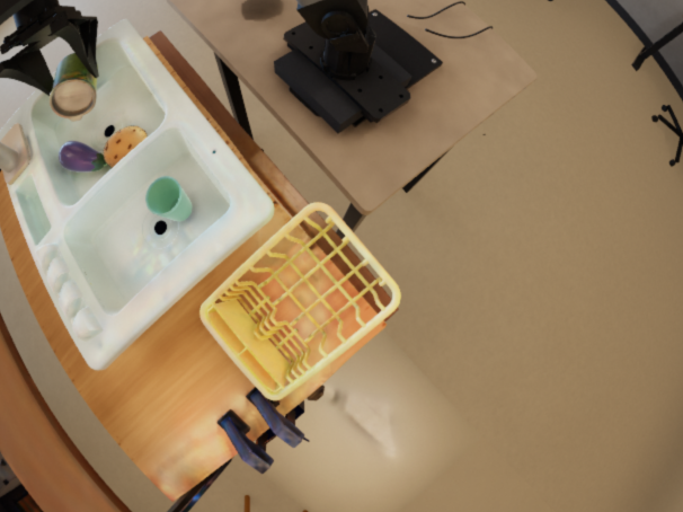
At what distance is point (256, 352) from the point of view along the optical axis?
1.079 ft

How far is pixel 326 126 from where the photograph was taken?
43.2cm

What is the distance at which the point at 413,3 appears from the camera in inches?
19.28

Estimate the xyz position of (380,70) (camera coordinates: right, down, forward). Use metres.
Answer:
(0.051, -0.255, 0.405)

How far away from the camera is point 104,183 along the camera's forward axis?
0.287 m

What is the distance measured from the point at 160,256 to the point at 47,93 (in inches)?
10.57

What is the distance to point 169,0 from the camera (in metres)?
0.437

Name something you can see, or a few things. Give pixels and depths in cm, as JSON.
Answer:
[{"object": "mint green cup", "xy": [166, 197], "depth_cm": 32.8}, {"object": "dark blue clamp", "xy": [257, 461], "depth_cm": 30.7}, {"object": "green patterned can", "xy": [63, 69], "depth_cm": 25.5}, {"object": "white faucet", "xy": [3, 155], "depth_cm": 24.0}, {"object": "yellow dish rack", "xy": [219, 317], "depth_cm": 34.0}]

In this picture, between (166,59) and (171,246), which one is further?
(166,59)

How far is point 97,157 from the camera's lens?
32.3 cm

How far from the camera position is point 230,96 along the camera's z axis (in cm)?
83.7

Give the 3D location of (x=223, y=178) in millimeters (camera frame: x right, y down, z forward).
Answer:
(-115, -74, 303)

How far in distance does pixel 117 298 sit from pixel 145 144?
0.169 m

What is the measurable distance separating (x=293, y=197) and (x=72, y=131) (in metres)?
0.352

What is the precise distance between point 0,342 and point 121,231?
0.712ft

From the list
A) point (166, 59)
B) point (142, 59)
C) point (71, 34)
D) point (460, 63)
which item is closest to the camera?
point (71, 34)

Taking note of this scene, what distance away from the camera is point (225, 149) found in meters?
0.308

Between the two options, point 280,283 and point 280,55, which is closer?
point 280,283
